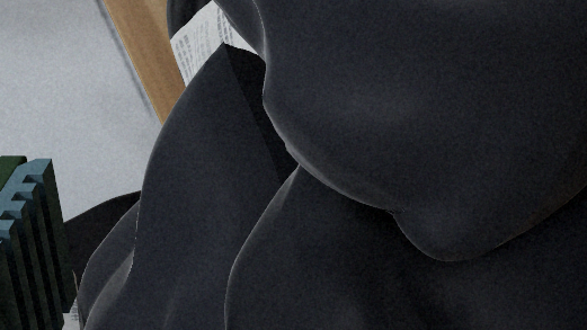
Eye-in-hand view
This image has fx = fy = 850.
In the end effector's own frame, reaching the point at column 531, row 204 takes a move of 34 millimeters right, 26 millimeters down and 43 millimeters forward.
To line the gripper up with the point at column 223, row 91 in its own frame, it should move 48 millimeters left and 66 millimeters down.
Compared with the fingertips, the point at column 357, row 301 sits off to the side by 1 millimeter left.
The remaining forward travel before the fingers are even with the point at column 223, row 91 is 166 millimeters.
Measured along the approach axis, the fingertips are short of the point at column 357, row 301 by 50 millimeters.
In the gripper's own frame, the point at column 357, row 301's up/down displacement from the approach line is 57 millimeters down.
